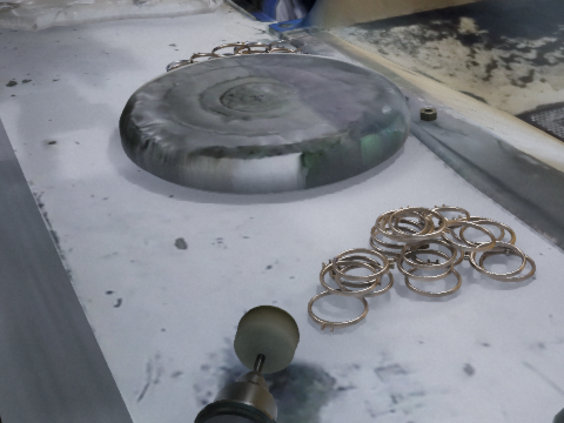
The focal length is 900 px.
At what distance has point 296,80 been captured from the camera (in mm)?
419

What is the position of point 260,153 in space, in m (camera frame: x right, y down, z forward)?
(-0.009, -0.023, 0.353)

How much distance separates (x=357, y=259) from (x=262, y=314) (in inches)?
2.61

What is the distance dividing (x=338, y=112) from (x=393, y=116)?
0.076 ft

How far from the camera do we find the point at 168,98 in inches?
15.99

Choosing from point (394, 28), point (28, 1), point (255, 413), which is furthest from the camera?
point (28, 1)

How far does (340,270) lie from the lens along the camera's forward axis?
0.30m

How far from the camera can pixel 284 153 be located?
0.35 m

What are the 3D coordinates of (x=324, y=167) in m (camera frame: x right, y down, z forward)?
(0.017, -0.017, 0.353)

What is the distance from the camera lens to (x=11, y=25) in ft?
1.84

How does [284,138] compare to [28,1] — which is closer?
[284,138]

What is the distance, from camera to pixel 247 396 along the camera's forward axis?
225mm

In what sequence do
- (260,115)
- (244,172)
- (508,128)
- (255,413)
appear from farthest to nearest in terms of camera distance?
(508,128), (260,115), (244,172), (255,413)

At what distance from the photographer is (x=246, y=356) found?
0.832 ft

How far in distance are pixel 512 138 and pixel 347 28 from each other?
0.554ft

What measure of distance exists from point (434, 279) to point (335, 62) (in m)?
0.18

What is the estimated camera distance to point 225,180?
13.90 inches

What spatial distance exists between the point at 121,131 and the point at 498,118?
0.19 metres

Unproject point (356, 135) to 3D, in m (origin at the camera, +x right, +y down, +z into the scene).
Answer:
(0.030, -0.031, 0.363)

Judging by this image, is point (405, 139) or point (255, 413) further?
point (405, 139)

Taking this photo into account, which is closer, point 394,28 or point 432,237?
point 432,237

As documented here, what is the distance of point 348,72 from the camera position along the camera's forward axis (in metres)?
0.42
